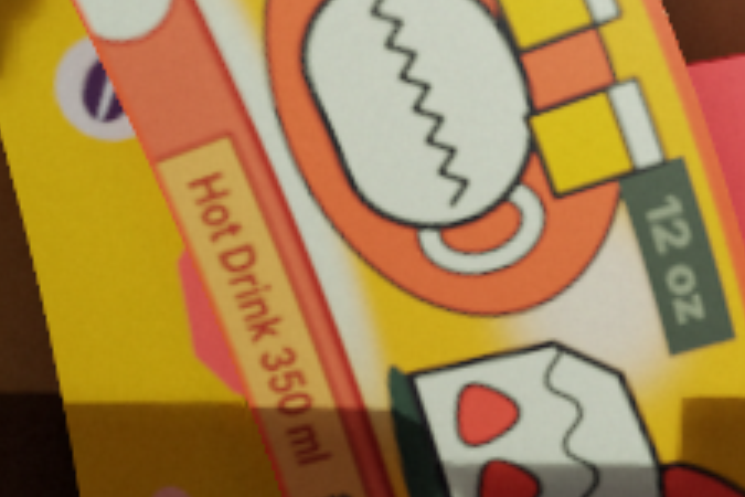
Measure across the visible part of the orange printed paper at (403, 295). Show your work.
Actual size ≈ 5.8 cm
Edges: (232, 363), (721, 170)
Size in the image = √((721 − 232)² + (363 − 170)²) = 526 px
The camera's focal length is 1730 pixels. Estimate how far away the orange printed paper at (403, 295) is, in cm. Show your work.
Depth = focal length × actual size ÷ size in the image = 1730 × 5.8 ÷ 526 = 19.1 cm
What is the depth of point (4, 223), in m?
0.196
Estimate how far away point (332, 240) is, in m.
0.189
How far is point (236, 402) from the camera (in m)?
0.197
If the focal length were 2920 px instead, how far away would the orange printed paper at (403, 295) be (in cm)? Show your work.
Depth = focal length × actual size ÷ size in the image = 2920 × 5.8 ÷ 526 = 32.2 cm
